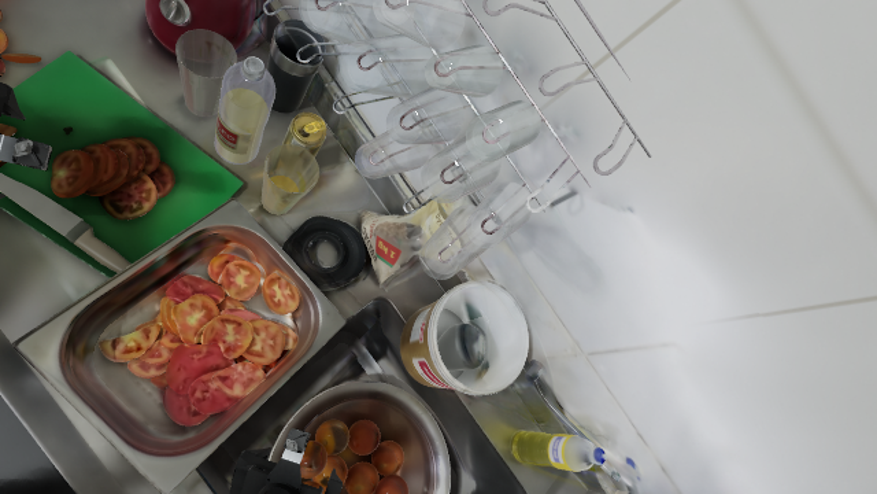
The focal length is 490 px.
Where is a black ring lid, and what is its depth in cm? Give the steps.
Location: (310, 231)
Edges: (303, 222), (354, 278)
Span in pixels = √((354 − 303)² + (278 − 222)²) = 76 px
Actual span ≈ 13.6 cm
Depth = focal length × actual span / span in pixels = 490 × 13.6 / 76 = 87.7 cm
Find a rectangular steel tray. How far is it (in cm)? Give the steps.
Location: (134, 299)
Edges: (122, 270), (256, 410)
Span in pixels = √((256 − 122)² + (410 − 270)²) = 194 px
Actual span ≈ 26.3 cm
Depth = focal length × actual span / span in pixels = 490 × 26.3 / 194 = 66.4 cm
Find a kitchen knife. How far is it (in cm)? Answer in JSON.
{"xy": [81, 232], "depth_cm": 71.2}
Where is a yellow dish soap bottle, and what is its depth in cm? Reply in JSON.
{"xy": [537, 446], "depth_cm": 89.3}
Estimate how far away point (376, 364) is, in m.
1.113
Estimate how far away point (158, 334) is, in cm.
73.1
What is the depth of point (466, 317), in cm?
97.0
